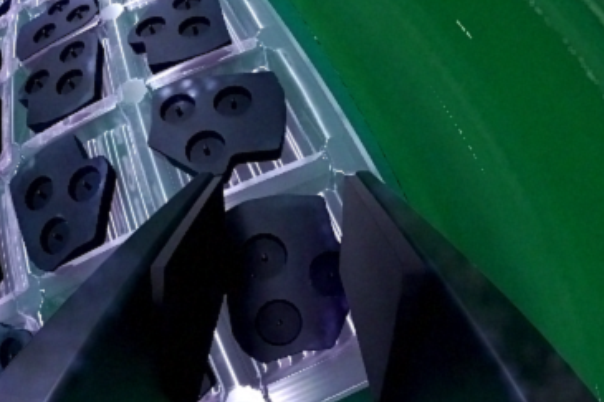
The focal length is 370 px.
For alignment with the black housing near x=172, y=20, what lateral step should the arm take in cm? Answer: Looks like 4.6 cm to the left.
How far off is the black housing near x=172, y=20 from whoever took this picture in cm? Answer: Looks like 12.7 cm.
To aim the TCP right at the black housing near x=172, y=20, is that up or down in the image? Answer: It has to go up to point at the black housing near x=172, y=20.
